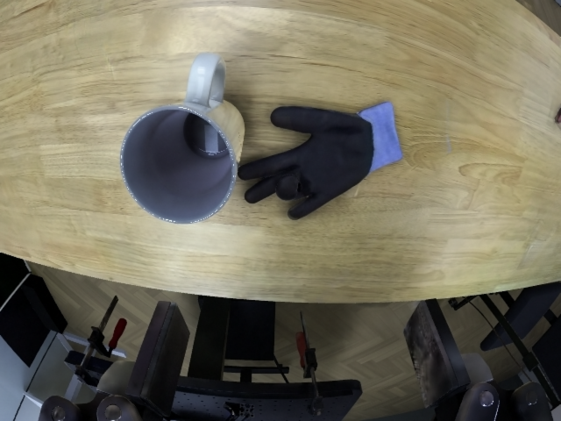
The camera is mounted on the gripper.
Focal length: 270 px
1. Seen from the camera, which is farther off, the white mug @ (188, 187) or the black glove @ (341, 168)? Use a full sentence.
Out of the white mug @ (188, 187) and the black glove @ (341, 168), the one further from the camera is the black glove.
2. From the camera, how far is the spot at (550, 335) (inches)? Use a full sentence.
In this image, the depth of the spot at (550, 335) is roughly 33.1 inches.
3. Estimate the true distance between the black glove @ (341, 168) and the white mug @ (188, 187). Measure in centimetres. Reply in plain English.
Straight-line distance, the black glove @ (341, 168) to the white mug @ (188, 187): 16.2 centimetres.
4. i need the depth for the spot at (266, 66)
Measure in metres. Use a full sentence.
The distance between the lens and the spot at (266, 66) is 0.245 metres.
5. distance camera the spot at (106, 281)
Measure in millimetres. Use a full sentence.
The distance between the lens and the spot at (106, 281) is 1307 millimetres.
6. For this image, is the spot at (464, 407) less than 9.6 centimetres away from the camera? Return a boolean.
true
